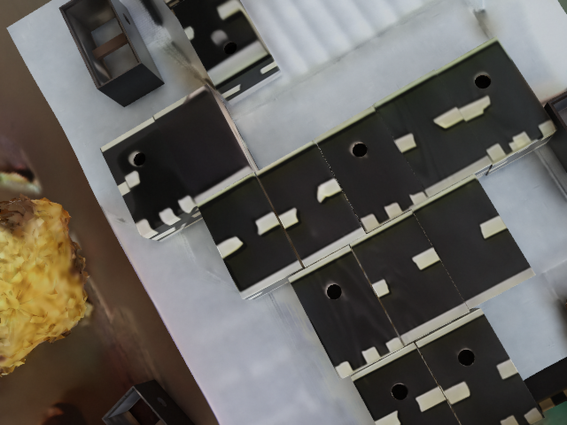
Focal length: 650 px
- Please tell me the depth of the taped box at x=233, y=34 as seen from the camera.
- 135 centimetres
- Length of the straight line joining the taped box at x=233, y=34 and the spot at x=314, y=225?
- 44 centimetres
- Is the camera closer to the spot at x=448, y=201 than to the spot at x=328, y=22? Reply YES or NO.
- YES
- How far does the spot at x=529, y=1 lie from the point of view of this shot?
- 136 centimetres
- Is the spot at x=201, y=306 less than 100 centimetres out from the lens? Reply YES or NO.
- NO
